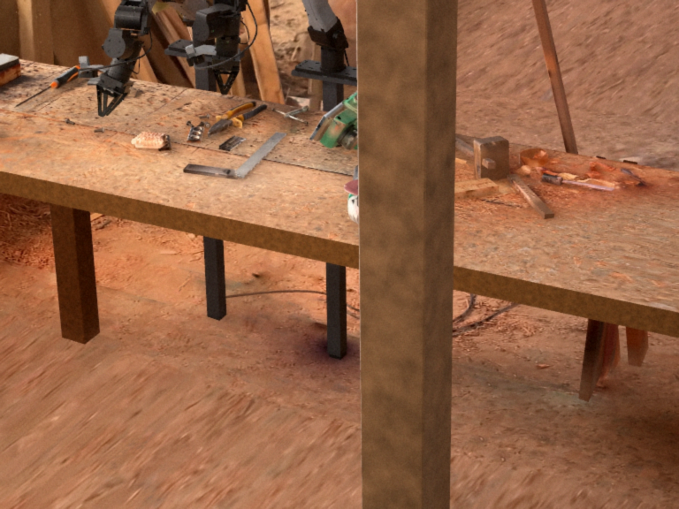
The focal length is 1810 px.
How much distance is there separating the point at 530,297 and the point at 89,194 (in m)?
1.099

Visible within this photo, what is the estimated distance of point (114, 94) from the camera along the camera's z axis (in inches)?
175.19

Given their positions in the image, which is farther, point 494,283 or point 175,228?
point 175,228

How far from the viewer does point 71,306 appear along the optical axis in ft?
16.892

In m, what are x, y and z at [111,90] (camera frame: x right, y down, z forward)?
(-0.559, -0.403, 4.436)

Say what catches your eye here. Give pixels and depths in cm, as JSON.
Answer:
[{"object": "wooden offcut", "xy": [477, 186], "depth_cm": 413.8}, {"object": "metal square ruler", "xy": [257, 158], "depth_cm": 433.9}, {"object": "yellow black pliers", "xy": [225, 122], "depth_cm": 451.0}]

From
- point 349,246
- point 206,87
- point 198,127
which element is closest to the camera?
point 349,246

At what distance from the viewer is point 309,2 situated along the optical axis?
465.7 cm

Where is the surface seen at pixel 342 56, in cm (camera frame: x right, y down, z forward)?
(0.8, -52.5, 479.4)

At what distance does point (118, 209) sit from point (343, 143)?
0.555 meters

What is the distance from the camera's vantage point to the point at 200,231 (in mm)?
4101

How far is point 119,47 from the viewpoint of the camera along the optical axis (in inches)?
171.76

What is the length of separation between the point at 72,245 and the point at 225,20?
952 millimetres

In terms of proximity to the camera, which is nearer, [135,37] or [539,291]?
[539,291]

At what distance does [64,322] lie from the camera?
5187mm

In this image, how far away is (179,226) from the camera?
4122 millimetres

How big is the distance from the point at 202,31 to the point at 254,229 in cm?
62.5

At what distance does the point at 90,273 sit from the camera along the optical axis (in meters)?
5.141
